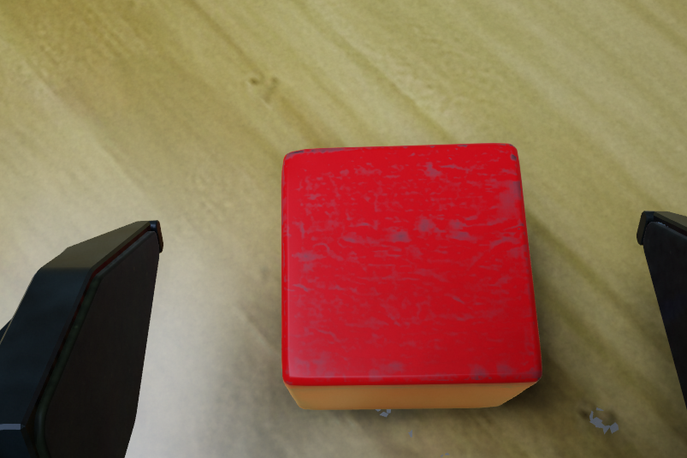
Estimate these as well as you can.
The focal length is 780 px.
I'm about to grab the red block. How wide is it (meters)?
approx. 0.04 metres
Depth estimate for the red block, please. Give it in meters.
approx. 0.12 metres
